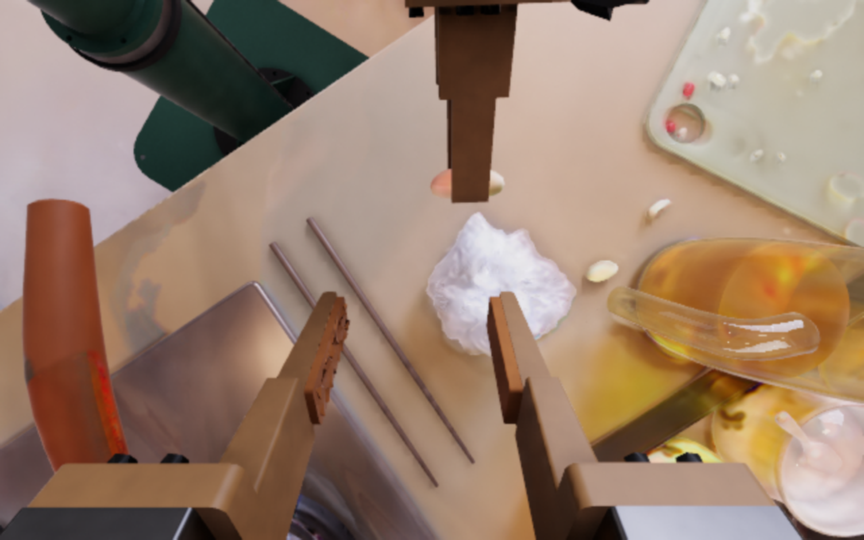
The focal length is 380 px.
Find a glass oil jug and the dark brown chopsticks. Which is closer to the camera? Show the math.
Glass oil jug: at (789, 294), depth ≈ 18.4 cm
Dark brown chopsticks: at (343, 272), depth ≈ 30.3 cm
Comparison: 18.4 < 30.3
Closer: glass oil jug
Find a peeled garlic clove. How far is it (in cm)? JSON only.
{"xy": [601, 272], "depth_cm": 29.7}
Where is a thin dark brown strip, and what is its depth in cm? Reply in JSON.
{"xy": [365, 380], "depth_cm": 30.8}
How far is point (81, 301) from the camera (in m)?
0.205
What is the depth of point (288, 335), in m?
0.307
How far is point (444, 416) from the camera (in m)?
0.311
